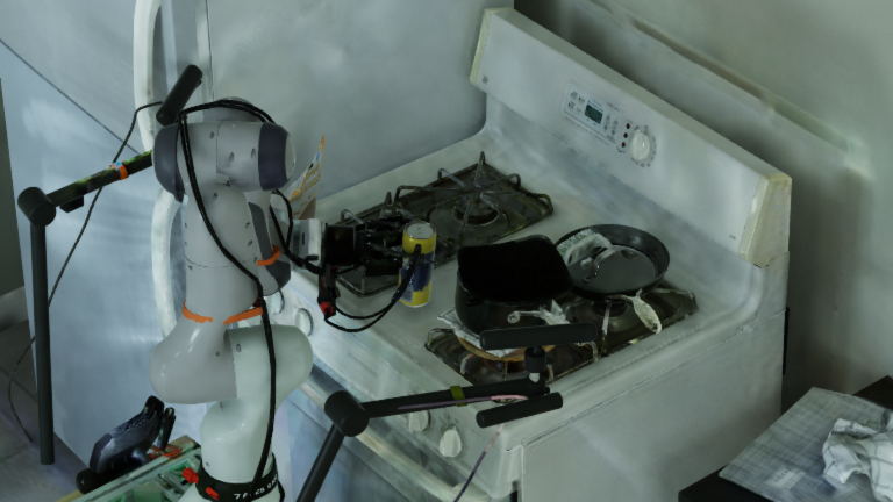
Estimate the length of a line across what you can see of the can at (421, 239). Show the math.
Physical span: about 5.7 cm
Edges: (402, 238), (435, 241)
Span in the image = sqrt((435 - 402)^2 + (241 - 238)^2) = 33 px
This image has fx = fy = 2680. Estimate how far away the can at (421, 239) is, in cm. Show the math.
Distance from the camera = focal length * physical span / span in the image = 2680 * 5.7 / 33 = 462.9 cm
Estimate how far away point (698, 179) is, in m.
4.594
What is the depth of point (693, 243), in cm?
470.8
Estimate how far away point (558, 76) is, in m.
4.837
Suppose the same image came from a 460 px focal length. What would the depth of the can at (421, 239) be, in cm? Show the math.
Distance from the camera = focal length * physical span / span in the image = 460 * 5.7 / 33 = 79.5 cm
